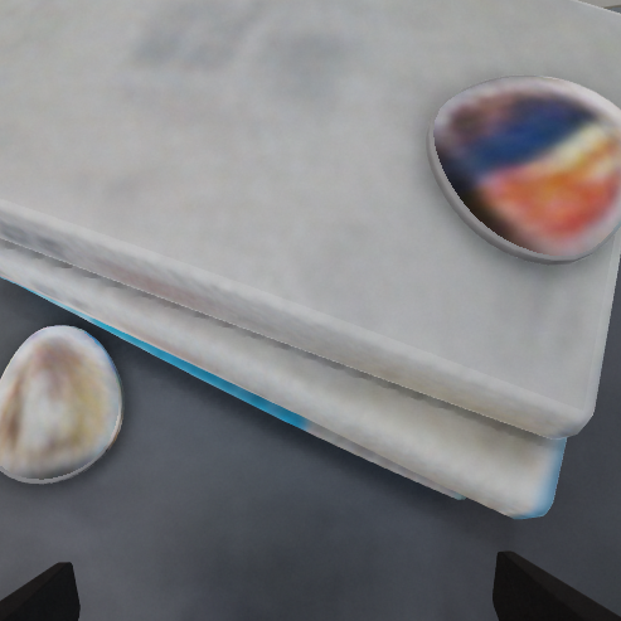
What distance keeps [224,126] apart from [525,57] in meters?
0.106

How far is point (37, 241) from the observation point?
14.4 cm

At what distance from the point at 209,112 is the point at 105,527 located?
161mm

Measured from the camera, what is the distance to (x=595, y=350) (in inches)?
5.31

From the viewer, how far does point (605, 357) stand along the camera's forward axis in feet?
0.710

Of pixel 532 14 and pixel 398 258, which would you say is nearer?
pixel 398 258

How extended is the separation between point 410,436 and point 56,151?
0.468 feet

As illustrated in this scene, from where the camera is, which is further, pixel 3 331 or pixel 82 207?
pixel 3 331

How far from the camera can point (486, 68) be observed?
16.1 centimetres

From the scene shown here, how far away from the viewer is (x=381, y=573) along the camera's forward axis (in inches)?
7.08

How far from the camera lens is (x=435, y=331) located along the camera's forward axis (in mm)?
132

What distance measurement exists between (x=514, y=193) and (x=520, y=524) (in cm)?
13.3

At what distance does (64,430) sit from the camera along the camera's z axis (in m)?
0.183

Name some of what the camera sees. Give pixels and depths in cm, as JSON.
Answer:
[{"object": "small cream oval trinket", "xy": [73, 398], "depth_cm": 18.7}]

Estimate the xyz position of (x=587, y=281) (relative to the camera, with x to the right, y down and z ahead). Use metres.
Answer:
(0.081, -0.008, 0.141)

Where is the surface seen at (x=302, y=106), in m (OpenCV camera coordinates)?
(-0.003, -0.067, 0.152)

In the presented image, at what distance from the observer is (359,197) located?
0.143 m

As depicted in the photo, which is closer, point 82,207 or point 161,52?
point 82,207
